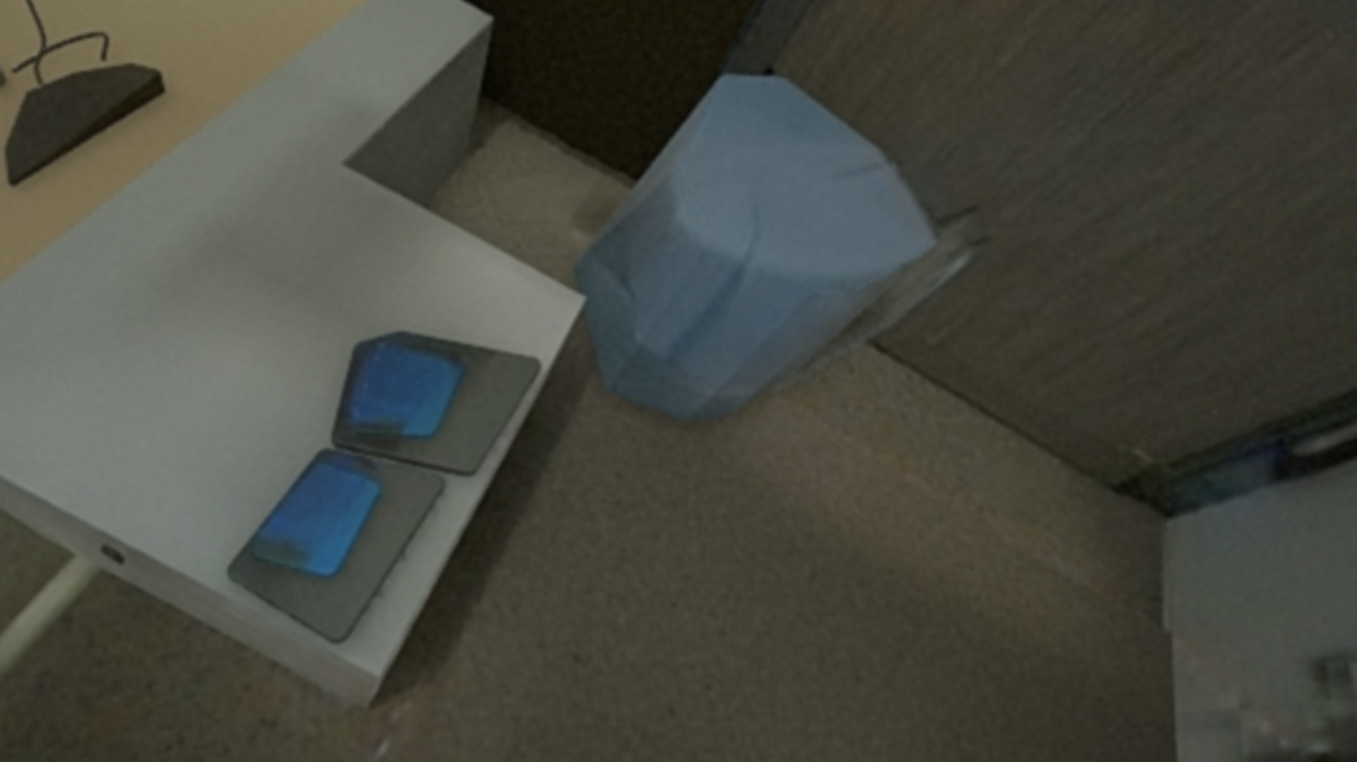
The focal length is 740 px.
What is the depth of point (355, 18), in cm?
102.6
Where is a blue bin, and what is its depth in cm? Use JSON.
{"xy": [798, 196], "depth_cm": 96.0}
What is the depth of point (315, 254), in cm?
82.2
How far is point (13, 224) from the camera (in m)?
0.745
